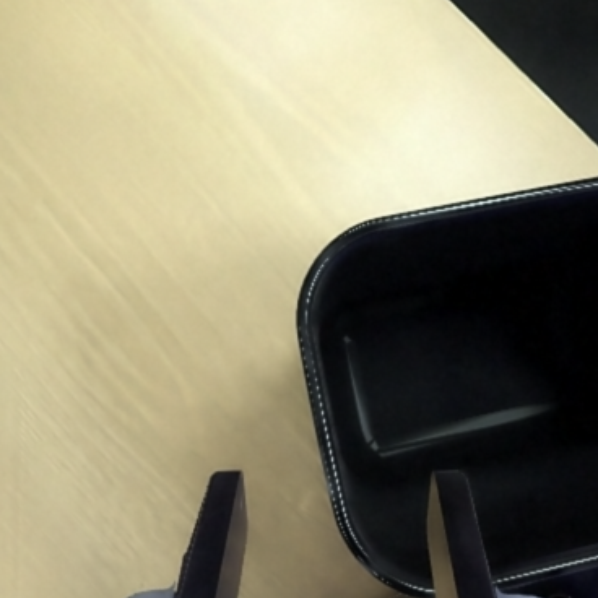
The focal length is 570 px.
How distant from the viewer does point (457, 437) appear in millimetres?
341

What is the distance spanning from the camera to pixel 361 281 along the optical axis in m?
0.285

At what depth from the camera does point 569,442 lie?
0.322m

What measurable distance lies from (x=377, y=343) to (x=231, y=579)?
24.4 centimetres

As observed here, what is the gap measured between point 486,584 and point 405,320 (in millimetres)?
256

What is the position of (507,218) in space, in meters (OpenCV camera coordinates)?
(0.081, -0.031, 0.214)

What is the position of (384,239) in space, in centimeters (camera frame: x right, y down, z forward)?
(3.2, -2.2, 20.9)

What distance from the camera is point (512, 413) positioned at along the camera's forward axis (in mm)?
345

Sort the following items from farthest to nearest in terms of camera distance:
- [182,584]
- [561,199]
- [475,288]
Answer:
[475,288] → [561,199] → [182,584]

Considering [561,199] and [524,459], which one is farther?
[524,459]

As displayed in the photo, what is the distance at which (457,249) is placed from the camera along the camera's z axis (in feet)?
0.829

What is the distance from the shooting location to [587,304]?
1.112 feet

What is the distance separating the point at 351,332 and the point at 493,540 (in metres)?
0.162

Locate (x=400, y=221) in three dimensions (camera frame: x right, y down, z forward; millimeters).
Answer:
(36, -27, 196)

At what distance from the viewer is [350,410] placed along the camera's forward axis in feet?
1.124

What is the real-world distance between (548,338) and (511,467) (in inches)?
3.67

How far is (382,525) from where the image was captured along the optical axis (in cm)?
23.6

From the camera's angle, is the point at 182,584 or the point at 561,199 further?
the point at 561,199

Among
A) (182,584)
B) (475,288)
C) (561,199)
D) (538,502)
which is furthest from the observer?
(475,288)

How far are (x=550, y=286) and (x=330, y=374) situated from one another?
150 millimetres

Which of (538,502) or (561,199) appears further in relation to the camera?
(538,502)

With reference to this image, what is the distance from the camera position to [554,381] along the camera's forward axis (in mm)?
348

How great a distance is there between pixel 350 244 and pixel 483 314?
0.615 feet
